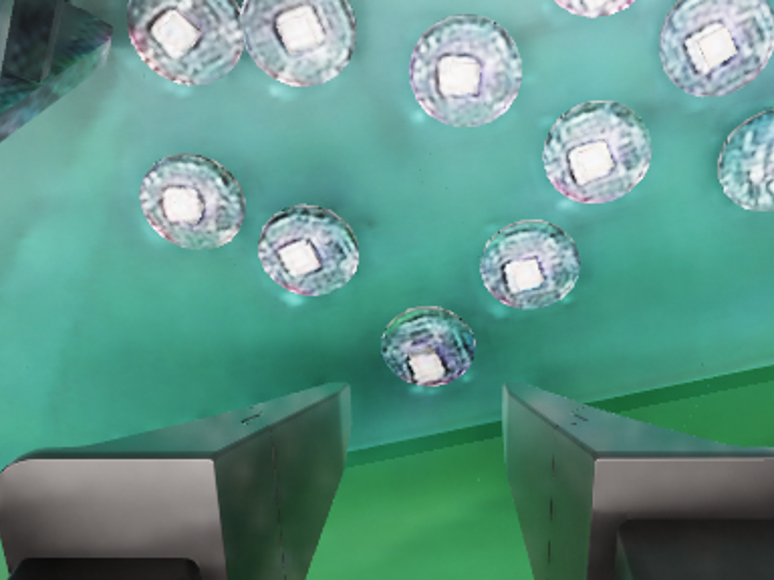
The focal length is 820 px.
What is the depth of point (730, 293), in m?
0.182
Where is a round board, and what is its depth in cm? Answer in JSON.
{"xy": [426, 337], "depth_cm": 18.5}
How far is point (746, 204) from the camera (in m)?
0.167
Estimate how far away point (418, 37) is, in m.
0.154
